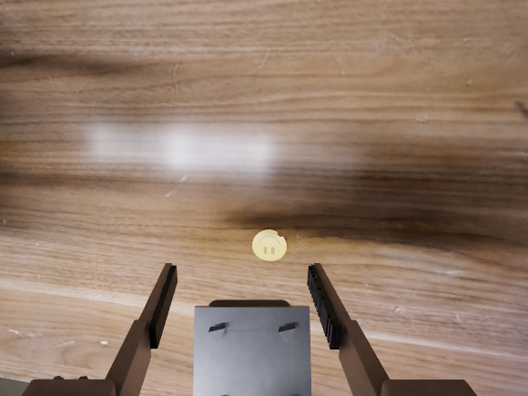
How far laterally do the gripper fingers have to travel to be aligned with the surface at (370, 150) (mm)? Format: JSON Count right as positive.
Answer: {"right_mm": 84}
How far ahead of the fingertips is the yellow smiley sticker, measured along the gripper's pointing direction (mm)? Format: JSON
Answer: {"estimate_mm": 55}
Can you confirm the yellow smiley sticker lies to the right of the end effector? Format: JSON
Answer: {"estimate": true}
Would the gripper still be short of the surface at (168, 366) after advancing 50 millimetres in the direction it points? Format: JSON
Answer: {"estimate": true}
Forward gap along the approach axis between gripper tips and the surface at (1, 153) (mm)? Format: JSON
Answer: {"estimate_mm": 95}
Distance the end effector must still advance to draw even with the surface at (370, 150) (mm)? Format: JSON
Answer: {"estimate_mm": 47}
